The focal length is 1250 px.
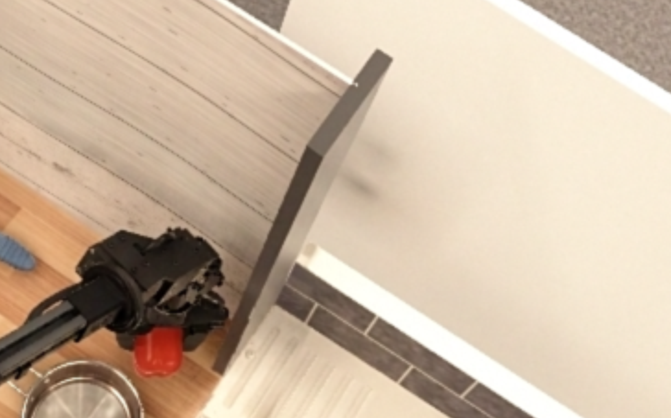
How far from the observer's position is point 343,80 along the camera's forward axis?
2.485ft

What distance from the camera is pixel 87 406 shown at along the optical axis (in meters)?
1.051

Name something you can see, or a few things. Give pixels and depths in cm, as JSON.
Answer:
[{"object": "fork", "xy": [21, 260], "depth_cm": 108.1}, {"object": "silver metal pan", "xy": [100, 411], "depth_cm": 105.2}]

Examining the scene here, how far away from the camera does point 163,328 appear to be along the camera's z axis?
102.6 cm

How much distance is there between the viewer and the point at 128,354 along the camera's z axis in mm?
1080

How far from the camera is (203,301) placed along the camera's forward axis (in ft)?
3.219

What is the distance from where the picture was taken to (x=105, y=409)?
105.3 centimetres

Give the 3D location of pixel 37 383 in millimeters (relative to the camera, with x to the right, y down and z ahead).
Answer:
(-243, 142, 1025)

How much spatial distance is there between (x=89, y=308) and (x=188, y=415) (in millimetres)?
289

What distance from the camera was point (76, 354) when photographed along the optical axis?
3.509 ft

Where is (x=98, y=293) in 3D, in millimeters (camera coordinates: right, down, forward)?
(-154, 55, 816)

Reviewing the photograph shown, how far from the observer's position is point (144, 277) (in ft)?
2.760
